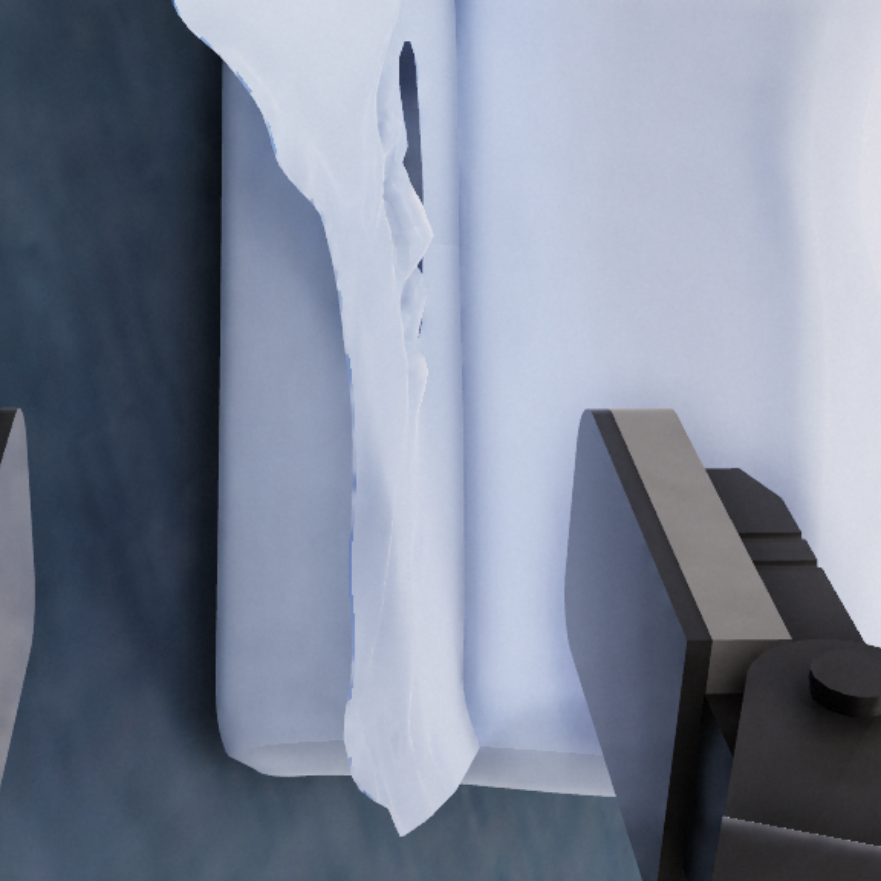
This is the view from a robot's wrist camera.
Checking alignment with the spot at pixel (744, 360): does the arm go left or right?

right

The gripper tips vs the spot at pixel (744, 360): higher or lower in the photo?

lower

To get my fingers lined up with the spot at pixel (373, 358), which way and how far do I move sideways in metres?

right: 0.007

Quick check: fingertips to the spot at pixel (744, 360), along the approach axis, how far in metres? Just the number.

0.030

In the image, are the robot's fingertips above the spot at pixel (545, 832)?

yes

